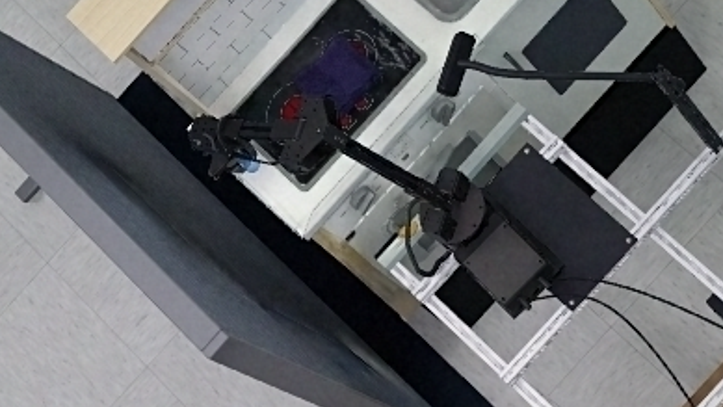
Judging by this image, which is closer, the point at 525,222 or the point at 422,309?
the point at 525,222

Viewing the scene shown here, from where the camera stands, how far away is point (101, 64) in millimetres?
4969

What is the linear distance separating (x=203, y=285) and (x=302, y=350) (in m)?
0.224

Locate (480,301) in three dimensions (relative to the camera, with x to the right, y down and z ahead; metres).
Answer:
(0.201, 0.166, 4.466)

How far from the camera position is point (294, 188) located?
394.6 cm

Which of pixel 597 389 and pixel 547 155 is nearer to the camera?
pixel 547 155

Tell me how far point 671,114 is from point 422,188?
0.929m

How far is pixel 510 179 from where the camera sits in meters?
3.856

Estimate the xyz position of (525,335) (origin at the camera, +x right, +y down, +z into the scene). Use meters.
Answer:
(0.276, 0.223, 4.477)

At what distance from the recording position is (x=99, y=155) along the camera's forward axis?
4.212 meters

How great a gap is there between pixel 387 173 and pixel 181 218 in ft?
2.284

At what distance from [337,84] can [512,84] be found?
0.291m

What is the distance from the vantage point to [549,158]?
3847 millimetres

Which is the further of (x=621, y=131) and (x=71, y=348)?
(x=71, y=348)

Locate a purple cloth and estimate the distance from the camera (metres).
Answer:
(350, 67), 3.952 metres

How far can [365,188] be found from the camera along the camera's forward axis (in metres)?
3.956

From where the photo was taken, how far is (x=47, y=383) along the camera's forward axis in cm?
480.0

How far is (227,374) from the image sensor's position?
4667 millimetres
